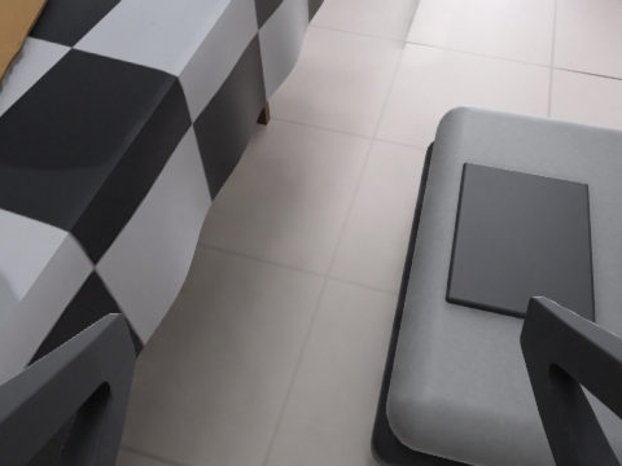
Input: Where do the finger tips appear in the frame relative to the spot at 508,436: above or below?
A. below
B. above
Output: B
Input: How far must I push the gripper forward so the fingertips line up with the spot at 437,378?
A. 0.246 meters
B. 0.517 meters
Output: A
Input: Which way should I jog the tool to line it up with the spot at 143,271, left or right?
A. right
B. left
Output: B
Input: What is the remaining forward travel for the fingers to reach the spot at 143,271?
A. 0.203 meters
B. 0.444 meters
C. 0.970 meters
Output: A
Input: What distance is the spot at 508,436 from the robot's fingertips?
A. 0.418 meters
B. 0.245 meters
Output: A
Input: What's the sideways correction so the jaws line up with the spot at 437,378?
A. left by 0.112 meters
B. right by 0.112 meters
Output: B
